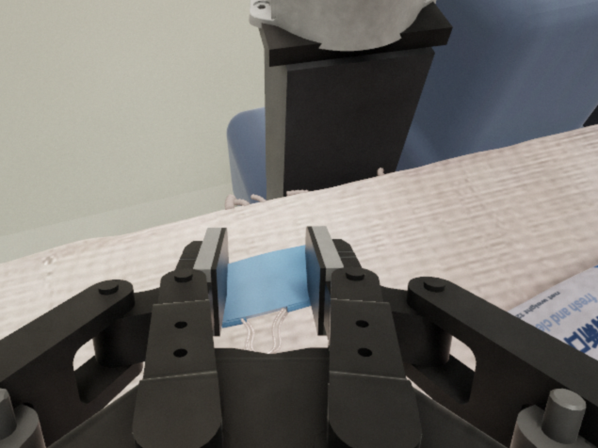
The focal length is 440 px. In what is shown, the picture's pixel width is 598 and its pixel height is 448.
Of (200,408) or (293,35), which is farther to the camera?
(293,35)

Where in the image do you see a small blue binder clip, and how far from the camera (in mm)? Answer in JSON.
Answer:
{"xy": [250, 289], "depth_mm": 153}

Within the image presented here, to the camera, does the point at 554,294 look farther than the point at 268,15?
No

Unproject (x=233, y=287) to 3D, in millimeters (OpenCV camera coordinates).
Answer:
(-24, 22, 152)

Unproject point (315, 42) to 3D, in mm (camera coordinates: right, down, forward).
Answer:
(13, -164, 404)

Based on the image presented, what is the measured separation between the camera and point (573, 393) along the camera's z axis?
0.257 feet

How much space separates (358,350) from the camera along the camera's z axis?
0.258 ft

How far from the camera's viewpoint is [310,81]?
0.422m

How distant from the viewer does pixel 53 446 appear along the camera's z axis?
0.063 metres

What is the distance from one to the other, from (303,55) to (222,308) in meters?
0.329

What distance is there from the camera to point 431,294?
10.9 cm

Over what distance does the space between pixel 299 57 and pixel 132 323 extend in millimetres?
357

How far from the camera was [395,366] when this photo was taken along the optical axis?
0.245ft

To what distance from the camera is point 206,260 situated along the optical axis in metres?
0.126

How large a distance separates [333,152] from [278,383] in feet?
1.467

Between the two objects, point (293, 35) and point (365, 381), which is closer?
point (365, 381)

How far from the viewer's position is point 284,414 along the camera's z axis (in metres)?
0.071

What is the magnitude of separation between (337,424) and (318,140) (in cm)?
44.6
